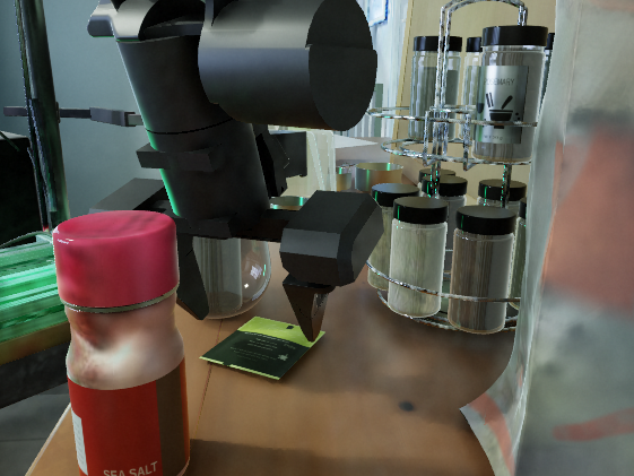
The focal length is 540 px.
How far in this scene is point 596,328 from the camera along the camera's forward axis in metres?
0.223

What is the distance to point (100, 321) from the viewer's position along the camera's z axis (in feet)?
0.768

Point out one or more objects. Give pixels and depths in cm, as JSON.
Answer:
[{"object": "red lid seasoning bottle", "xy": [145, 409], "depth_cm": 24.9}, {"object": "spice jar", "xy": [414, 241], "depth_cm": 40.6}, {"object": "green packet", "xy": [249, 347], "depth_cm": 39.6}]

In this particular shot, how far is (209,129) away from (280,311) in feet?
0.746

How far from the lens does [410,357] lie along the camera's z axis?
1.292ft

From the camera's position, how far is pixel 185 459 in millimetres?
279

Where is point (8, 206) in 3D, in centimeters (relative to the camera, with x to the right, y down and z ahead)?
(-52.2, -5.4, 92.2)

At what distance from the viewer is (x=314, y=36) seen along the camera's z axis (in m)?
0.211

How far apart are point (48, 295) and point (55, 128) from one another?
0.352m

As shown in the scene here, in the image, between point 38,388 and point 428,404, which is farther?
point 38,388

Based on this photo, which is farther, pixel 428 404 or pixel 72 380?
pixel 428 404

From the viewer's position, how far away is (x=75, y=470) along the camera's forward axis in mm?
284

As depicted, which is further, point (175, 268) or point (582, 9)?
point (175, 268)

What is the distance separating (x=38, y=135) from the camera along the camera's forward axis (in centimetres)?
86.2

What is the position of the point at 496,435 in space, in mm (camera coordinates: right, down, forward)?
(95, 104, 282)

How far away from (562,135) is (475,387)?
19.7 cm

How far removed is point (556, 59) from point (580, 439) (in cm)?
16.8

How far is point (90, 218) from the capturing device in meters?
0.254
